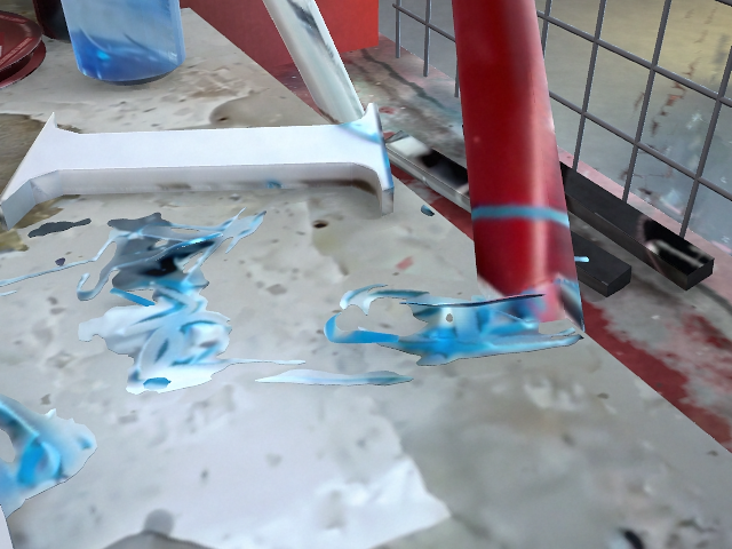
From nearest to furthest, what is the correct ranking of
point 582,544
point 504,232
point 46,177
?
point 582,544
point 504,232
point 46,177

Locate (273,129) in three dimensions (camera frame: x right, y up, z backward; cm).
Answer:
(-5.5, 8.7, -47.7)

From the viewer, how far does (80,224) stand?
0.42 metres

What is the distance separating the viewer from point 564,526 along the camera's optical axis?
0.891ft

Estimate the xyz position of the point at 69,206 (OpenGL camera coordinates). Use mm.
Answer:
(-164, 38, -440)

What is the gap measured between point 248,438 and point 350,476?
0.04m

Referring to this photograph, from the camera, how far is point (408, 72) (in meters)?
0.77

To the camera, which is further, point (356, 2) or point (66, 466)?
point (356, 2)

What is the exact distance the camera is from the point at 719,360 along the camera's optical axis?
1.441 feet

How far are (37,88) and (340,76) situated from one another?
217 mm

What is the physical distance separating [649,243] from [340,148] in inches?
8.14

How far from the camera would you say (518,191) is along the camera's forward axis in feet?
1.27

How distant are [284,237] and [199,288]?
2.27 inches

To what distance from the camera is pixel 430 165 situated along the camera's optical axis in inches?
23.15

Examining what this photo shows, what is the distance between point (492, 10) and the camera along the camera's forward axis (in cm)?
44.0

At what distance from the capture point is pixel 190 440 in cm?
30.3

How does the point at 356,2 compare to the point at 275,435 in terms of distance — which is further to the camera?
the point at 356,2

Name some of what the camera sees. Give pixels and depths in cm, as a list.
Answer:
- black rectangular bar (617, 219): 52.6 cm
